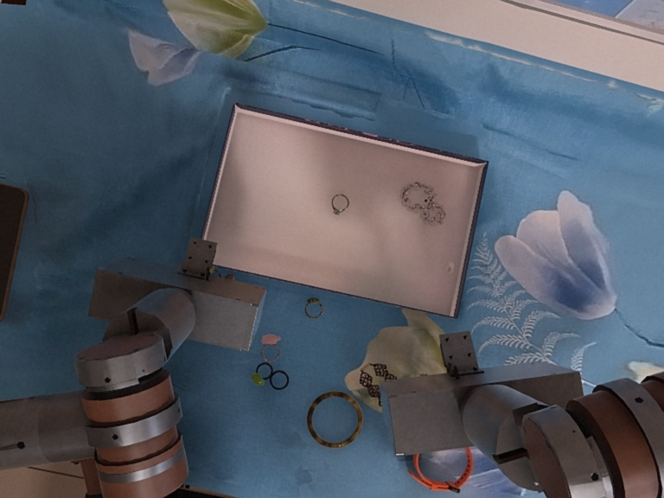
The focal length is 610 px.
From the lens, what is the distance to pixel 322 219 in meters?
0.722

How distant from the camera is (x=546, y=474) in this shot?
0.311 m

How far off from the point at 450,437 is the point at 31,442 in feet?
0.930

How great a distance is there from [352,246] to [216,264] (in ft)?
0.526

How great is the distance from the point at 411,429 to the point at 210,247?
27.5 centimetres

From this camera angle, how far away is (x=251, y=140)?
72.5 centimetres

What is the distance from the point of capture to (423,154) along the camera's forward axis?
2.410 feet

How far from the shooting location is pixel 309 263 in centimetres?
71.7

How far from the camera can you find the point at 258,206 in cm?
71.9

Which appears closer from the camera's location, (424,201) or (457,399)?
(457,399)

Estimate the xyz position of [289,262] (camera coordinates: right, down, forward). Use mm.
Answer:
(-50, 16, 715)

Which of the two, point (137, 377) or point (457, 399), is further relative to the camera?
point (457, 399)

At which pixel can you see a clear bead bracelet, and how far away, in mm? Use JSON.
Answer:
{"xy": [440, 218], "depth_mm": 714}

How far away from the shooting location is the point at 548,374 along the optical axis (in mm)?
454

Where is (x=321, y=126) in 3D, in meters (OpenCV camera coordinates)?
(-0.013, -0.143, 0.713)

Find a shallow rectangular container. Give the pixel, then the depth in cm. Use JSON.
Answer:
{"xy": [305, 243], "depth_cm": 71.8}

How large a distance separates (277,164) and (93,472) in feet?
1.369

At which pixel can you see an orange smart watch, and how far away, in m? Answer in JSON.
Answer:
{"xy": [456, 486], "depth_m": 0.690}

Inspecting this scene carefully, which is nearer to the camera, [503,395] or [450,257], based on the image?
[503,395]

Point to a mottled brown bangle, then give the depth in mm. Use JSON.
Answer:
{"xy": [309, 417], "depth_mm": 692}

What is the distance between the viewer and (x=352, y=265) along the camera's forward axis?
71.9cm
